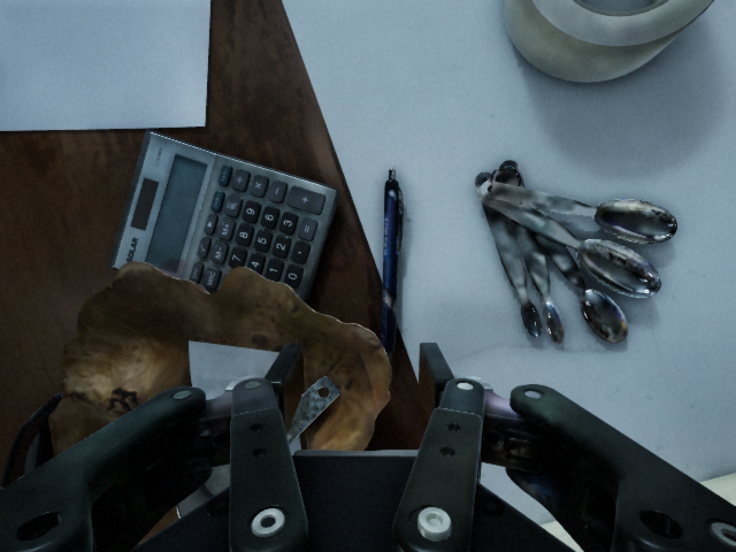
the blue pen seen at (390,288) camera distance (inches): 9.8
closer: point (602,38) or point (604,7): point (602,38)
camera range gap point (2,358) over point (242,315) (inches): 2.7
